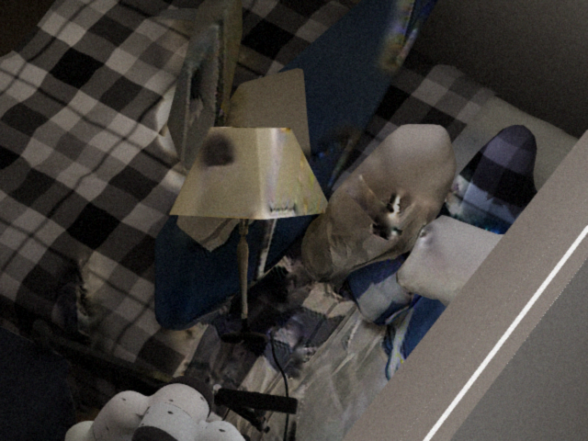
<question>Find the distance between the lamp at 264,186 and the camera. (Unit: meters)</question>
<answer>4.28</answer>
<question>Tell me which of point 69,424 and point 549,414 is more distant from the lens.</question>
<answer>point 69,424</answer>
<question>Would point 368,164 be more than 3 m from the camera in this shot? True or false?</question>
<answer>true</answer>
<question>Estimate the distance between the camera and point 349,185. (Unit: meters)</question>
<answer>4.47</answer>
<question>Tell me the distance from the viewpoint to point 347,429. (Unit: meters)</question>
<answer>4.36</answer>
